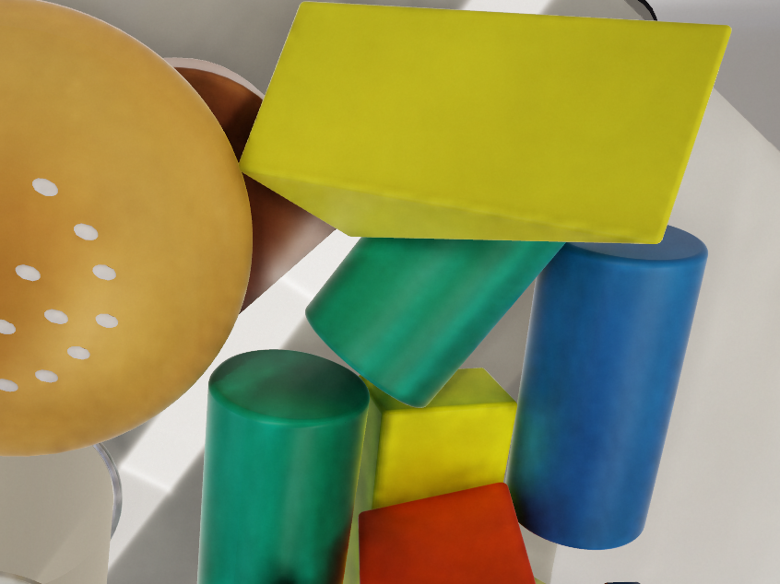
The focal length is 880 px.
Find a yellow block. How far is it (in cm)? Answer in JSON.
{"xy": [554, 139], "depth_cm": 11.5}
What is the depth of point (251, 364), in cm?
16.7
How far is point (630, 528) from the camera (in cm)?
17.8
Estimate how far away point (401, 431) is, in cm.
17.1
